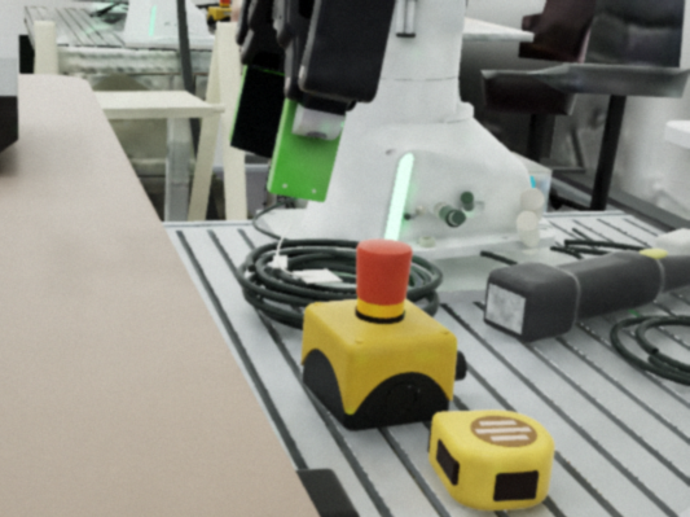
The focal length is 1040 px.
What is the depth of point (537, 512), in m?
0.544
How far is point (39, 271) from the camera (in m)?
0.464
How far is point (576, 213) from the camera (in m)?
1.128
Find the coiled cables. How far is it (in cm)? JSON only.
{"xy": [319, 296], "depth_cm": 74.4}
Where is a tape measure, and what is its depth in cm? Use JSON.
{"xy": [487, 455], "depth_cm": 53.1}
